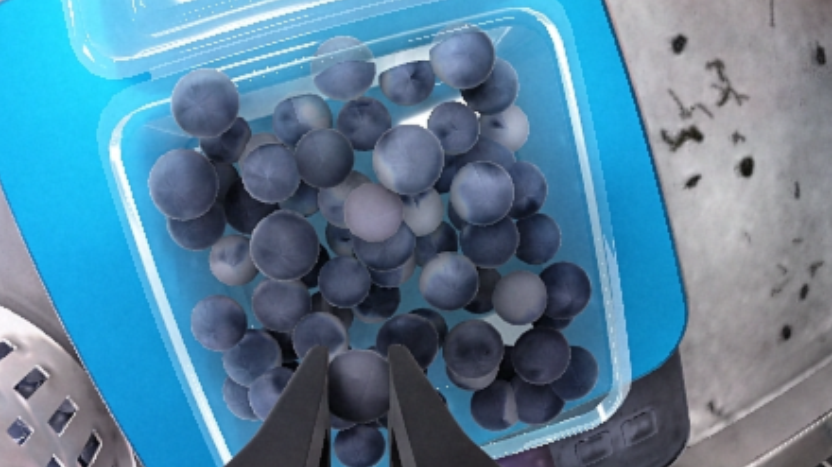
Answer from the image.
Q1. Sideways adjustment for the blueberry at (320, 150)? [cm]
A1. 0.7 cm left

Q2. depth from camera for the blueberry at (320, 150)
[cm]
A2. ~13.0 cm

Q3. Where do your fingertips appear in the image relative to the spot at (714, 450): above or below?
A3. above

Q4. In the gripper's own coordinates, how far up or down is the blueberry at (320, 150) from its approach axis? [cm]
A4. 2.7 cm up

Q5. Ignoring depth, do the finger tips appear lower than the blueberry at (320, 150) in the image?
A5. yes

